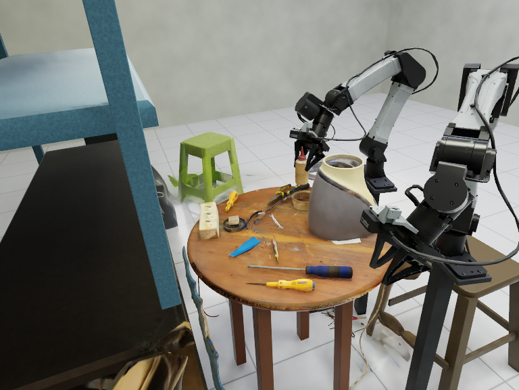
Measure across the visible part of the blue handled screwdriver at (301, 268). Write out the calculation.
Real span ≈ 25.6 cm
Edge pixels: (247, 265), (352, 272)
Apparent span = √((352 - 247)² + (272 - 265)²) = 105 px
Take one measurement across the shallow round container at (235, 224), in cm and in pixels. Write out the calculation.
Real span ≈ 6.7 cm
Edge pixels: (223, 226), (245, 224)
Apparent span = √((245 - 223)² + (226 - 224)²) = 22 px
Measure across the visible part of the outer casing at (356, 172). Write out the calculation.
Real span ≈ 9.0 cm
Edge pixels: (346, 188), (364, 161)
Apparent span = √((364 - 346)² + (188 - 161)²) = 32 px
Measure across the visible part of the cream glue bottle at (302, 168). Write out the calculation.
Real span ≈ 9.0 cm
Edge pixels: (302, 157), (302, 185)
Apparent span = 185 - 157 = 28 px
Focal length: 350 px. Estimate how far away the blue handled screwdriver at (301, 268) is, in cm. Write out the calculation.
Distance from the camera = focal length × real span / apparent span = 350 × 25.6 / 105 = 85.3 cm
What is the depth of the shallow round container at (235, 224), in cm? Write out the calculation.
Distance from the camera = focal length × real span / apparent span = 350 × 6.7 / 22 = 106.6 cm
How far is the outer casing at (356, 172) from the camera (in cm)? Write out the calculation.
Distance from the camera = focal length × real span / apparent span = 350 × 9.0 / 32 = 98.4 cm
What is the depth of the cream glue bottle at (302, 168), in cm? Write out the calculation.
Distance from the camera = focal length × real span / apparent span = 350 × 9.0 / 28 = 112.5 cm
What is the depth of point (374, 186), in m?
1.196
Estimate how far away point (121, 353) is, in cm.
62.8
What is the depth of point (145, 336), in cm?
65.8
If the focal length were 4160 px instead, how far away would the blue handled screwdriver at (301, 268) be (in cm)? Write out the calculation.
Distance from the camera = focal length × real span / apparent span = 4160 × 25.6 / 105 = 1014.2 cm
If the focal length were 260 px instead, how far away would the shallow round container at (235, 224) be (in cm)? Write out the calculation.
Distance from the camera = focal length × real span / apparent span = 260 × 6.7 / 22 = 79.2 cm
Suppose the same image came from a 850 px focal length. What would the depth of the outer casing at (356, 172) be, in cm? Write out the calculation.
Distance from the camera = focal length × real span / apparent span = 850 × 9.0 / 32 = 239.1 cm
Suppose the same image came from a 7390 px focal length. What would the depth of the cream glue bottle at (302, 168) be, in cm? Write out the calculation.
Distance from the camera = focal length × real span / apparent span = 7390 × 9.0 / 28 = 2375.4 cm
